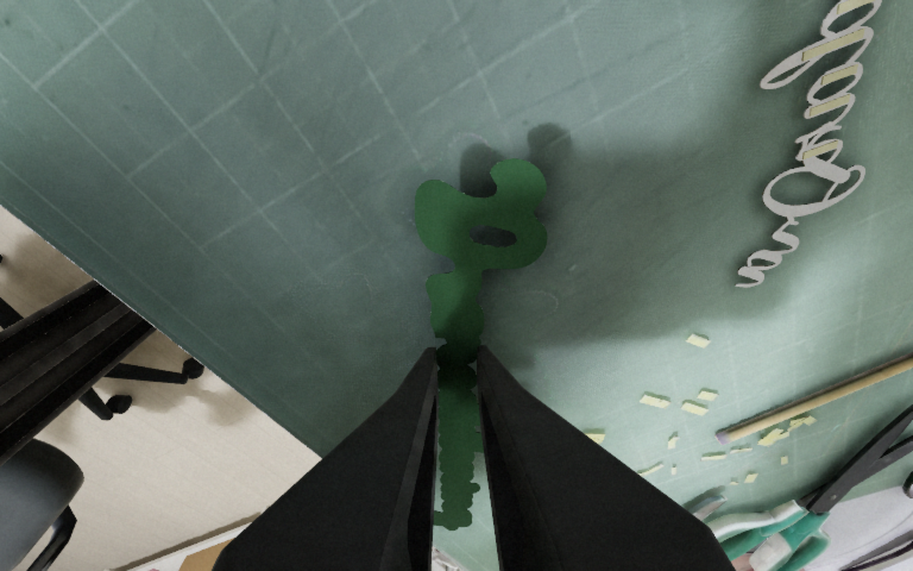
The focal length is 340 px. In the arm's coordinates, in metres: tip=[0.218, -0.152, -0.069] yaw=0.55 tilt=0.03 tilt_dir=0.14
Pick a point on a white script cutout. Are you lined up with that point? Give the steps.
White script cutout: pixel (830, 41)
Going straight down, the gripper lands at: (453, 323)
Offset right in the image ≈ 0.101 m
Offset up in the image ≈ 0.087 m
Image right, in the arm's axes = (cos(yaw), sin(yaw)) = (cos(0.55), sin(0.55)) = (0.853, 0.523)
Image up, in the arm's axes = (-sin(yaw), cos(yaw)) = (-0.523, 0.853)
Move = offset right × image right + offset up × image up = 0.101 × (0.853, 0.523) + 0.087 × (-0.523, 0.853) = (0.041, 0.127) m
Goal = tip + move = (0.218, -0.152) + (0.041, 0.127) = (0.259, -0.025) m
Distance to move = √(0.041² + 0.127²) = 0.133 m
Lined up (within 0.02 m)? 0.133 ≥ 0.02, so no
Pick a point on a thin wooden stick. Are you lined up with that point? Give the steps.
Thin wooden stick: pixel (789, 412)
Going straight down, the gripper lands at: (453, 323)
Offset right in the image ≈ 0.159 m
Offset up in the image ≈ -0.059 m
Image right, in the arm's axes = (cos(yaw), sin(yaw)) = (cos(0.55), sin(0.55)) = (0.853, 0.523)
Image up, in the arm's axes = (-sin(yaw), cos(yaw)) = (-0.523, 0.853)
Move = offset right × image right + offset up × image up = 0.159 × (0.853, 0.523) + (-0.059) × (-0.523, 0.853) = (0.166, 0.033) m
Goal = tip + move = (0.218, -0.152) + (0.166, 0.033) = (0.384, -0.119) m
Distance to move = √(0.166² + 0.033²) = 0.169 m
Lined up (within 0.02 m)? 0.169 ≥ 0.02, so no
